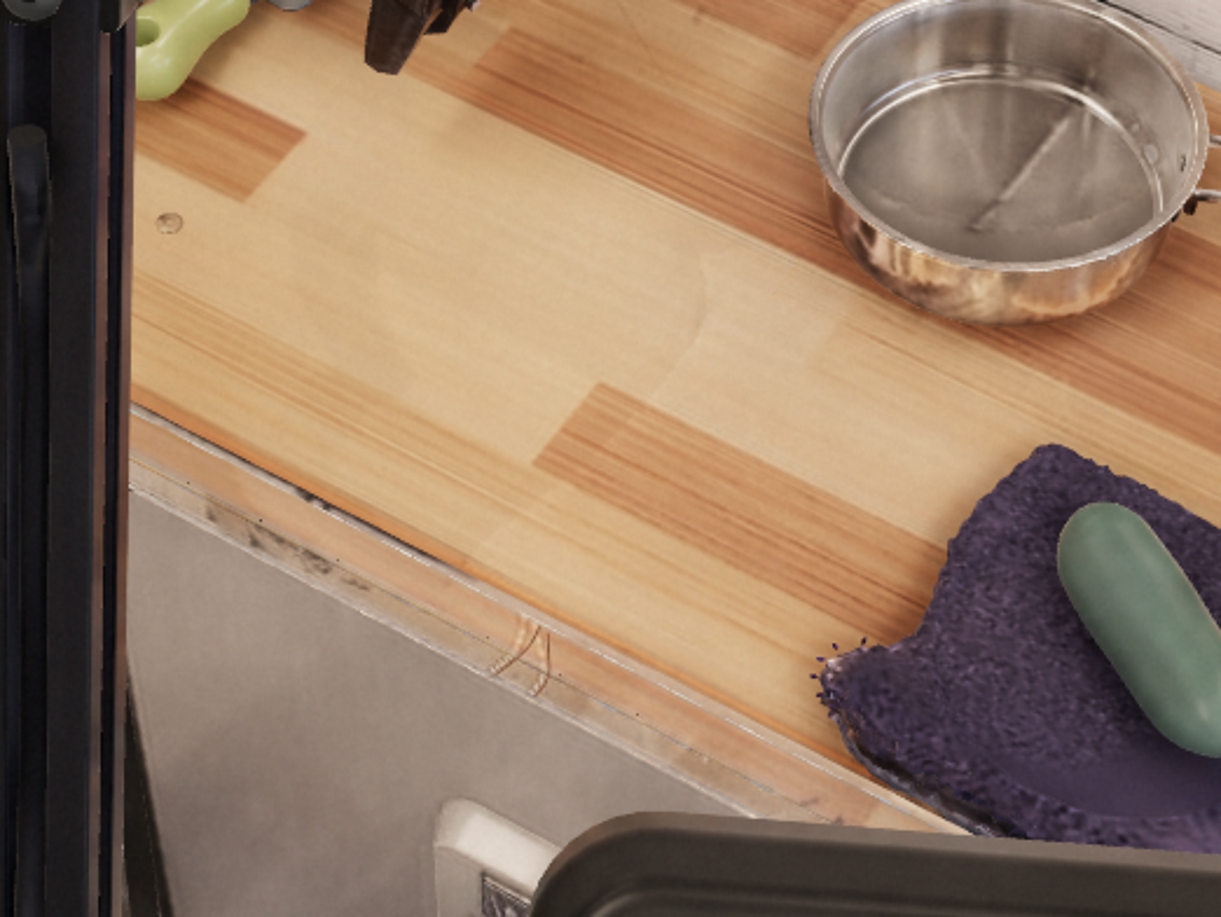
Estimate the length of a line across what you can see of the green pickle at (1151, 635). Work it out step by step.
True size: about 2.4 cm
Edge pixels: (1111, 662), (1202, 602)
Size in pixels = sqrt((1202 - 1111)^2 + (662 - 602)^2) = 109 px
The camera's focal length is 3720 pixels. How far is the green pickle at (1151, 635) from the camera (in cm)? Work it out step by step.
Depth = focal length * true size / size in pixels = 3720 * 2.4 / 109 = 81.9 cm
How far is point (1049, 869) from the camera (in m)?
0.392
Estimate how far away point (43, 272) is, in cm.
53.6
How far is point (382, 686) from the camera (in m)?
0.955
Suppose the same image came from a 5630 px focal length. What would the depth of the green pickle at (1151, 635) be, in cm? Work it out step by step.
Depth = focal length * true size / size in pixels = 5630 * 2.4 / 109 = 124.0 cm
